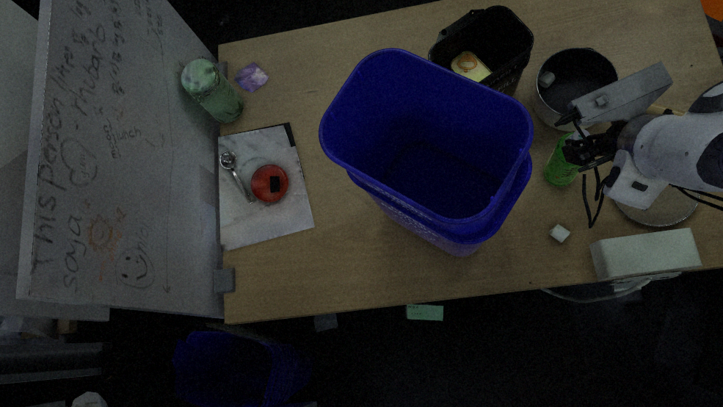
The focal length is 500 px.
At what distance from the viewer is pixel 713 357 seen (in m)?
1.534

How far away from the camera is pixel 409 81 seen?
829 millimetres

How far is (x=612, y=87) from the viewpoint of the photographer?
0.699 metres

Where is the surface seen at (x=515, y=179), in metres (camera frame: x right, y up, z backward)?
(0.273, 0.042, -0.897)

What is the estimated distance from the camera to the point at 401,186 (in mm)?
1020

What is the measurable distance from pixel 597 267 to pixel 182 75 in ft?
3.216

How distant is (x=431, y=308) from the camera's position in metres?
1.795

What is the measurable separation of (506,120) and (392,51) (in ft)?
0.658

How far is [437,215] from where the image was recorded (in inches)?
26.59

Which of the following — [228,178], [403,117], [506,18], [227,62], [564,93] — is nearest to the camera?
[403,117]

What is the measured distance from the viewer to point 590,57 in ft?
3.605

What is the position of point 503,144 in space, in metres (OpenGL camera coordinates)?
(0.232, 0.097, -0.827)

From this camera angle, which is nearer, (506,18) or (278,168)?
(506,18)

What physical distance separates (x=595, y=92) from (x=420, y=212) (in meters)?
0.298

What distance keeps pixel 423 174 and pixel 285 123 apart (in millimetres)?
414

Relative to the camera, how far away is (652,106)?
1019 mm

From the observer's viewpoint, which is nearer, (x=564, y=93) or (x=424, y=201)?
(x=424, y=201)
